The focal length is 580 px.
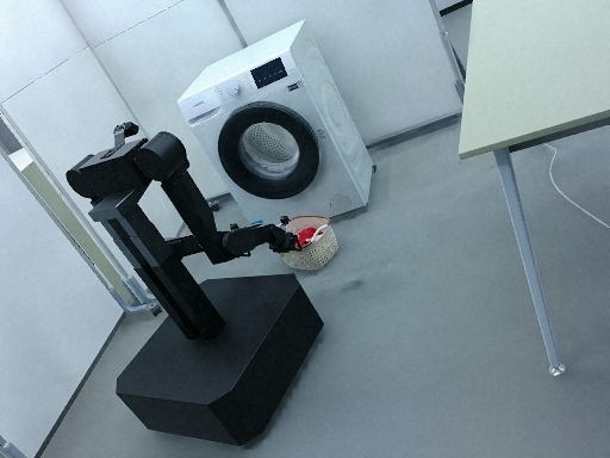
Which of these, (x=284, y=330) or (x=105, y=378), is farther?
(x=105, y=378)

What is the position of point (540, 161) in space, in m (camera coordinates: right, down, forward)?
(1.006, -0.288, 2.469)

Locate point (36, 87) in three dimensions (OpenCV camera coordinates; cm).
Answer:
(-127.5, -67.0, 274.1)

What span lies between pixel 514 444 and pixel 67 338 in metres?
1.945

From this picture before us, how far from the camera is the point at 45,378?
7.945 feet

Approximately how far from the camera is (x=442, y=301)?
203.9cm

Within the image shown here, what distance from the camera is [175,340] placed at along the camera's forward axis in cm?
217.9

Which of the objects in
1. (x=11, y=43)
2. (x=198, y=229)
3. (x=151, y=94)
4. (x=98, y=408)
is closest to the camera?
(x=198, y=229)

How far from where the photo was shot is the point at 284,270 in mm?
2730

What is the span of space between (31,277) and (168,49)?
1.451 metres

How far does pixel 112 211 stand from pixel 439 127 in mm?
2019

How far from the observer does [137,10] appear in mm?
3104

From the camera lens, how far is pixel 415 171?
2.926 m

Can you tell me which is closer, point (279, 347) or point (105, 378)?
point (279, 347)

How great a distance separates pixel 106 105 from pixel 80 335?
132.0 centimetres

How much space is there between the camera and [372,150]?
3.377 m

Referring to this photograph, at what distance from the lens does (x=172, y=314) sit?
6.806 feet
